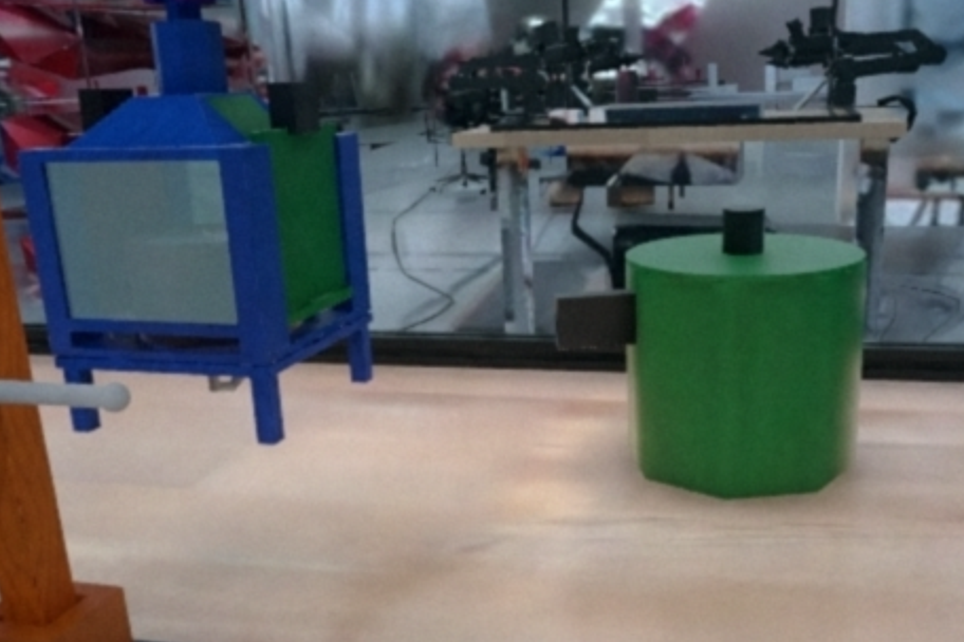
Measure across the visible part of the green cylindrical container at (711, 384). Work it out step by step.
Real size ≈ 9.5 cm
Opposite edges: (710, 280), (714, 495)
Apparent size = sqrt((714 - 710)^2 + (495 - 280)^2) = 215 px
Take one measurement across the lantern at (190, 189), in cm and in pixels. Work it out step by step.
Real size ≈ 12.3 cm
Opposite edges: (176, 2), (204, 362)
Apparent size = sqrt((204 - 176)^2 + (362 - 2)^2) = 361 px
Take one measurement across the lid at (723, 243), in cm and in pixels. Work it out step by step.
Real size ≈ 9.6 cm
Opposite edges: (643, 243), (851, 243)
Apparent size = 851 - 643 = 208 px
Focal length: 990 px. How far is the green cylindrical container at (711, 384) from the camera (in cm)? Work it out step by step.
Depth = focal length * real size / apparent size = 990 * 9.5 / 215 = 43.7 cm
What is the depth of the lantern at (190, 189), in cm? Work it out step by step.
Depth = focal length * real size / apparent size = 990 * 12.3 / 361 = 33.7 cm
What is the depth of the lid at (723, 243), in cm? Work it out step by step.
Depth = focal length * real size / apparent size = 990 * 9.6 / 208 = 45.7 cm
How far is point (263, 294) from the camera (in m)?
0.322
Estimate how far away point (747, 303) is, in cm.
40.6
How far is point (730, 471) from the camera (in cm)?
42.8
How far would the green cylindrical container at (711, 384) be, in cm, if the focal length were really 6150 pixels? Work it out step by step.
Depth = focal length * real size / apparent size = 6150 * 9.5 / 215 = 271.7 cm
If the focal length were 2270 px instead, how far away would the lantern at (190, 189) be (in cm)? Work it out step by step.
Depth = focal length * real size / apparent size = 2270 * 12.3 / 361 = 77.3 cm
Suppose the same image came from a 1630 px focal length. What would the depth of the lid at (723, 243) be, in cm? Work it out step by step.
Depth = focal length * real size / apparent size = 1630 * 9.6 / 208 = 75.2 cm
